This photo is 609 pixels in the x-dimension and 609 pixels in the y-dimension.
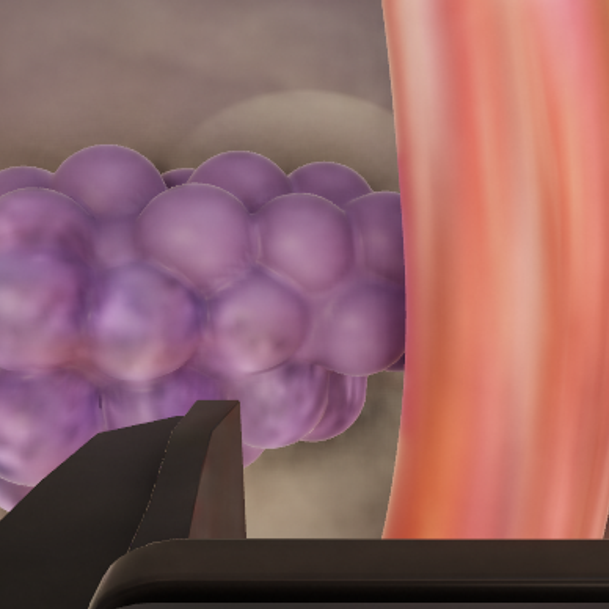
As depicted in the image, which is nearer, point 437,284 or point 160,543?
point 160,543

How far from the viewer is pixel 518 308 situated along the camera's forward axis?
0.415 feet

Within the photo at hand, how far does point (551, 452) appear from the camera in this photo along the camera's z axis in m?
0.134

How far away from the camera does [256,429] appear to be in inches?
6.03

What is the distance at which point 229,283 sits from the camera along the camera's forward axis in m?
0.146

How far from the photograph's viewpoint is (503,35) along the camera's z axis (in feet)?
0.376

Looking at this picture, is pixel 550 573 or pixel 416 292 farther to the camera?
pixel 416 292

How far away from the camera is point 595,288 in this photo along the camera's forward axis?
12.6 centimetres

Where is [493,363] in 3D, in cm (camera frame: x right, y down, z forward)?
(2.0, 0.6, 13.0)

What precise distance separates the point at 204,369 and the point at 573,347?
0.147 feet

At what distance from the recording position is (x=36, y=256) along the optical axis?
0.460ft

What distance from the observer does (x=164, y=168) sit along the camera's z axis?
17.7cm

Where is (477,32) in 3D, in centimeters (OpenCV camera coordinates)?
(1.6, -2.6, 11.5)

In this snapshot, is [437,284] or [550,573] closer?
[550,573]

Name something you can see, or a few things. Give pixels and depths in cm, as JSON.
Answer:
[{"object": "toy hot dog", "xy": [545, 258], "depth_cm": 12.4}]

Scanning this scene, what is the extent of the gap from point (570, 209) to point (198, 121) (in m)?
0.069
